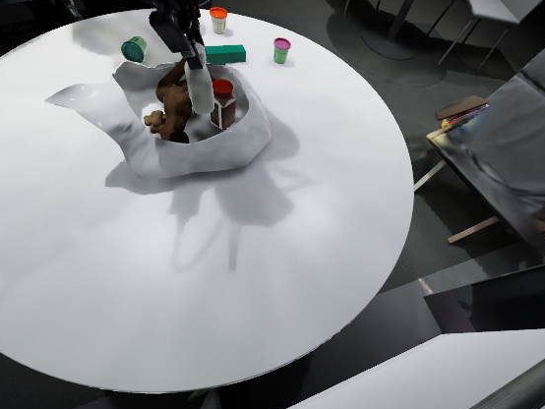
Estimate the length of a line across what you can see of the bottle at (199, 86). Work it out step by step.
True size: about 8.2 cm
Opposite edges: (197, 69), (204, 113)
Apparent size = sqrt((204 - 197)^2 + (113 - 69)^2) = 45 px
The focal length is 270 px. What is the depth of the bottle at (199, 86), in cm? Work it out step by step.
Distance from the camera = focal length * true size / apparent size = 270 * 8.2 / 45 = 49.2 cm
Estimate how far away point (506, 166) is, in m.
1.408
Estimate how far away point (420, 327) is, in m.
1.218
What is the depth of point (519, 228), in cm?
120.4
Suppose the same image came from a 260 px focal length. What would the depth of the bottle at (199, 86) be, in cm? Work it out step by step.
Distance from the camera = focal length * true size / apparent size = 260 * 8.2 / 45 = 47.4 cm
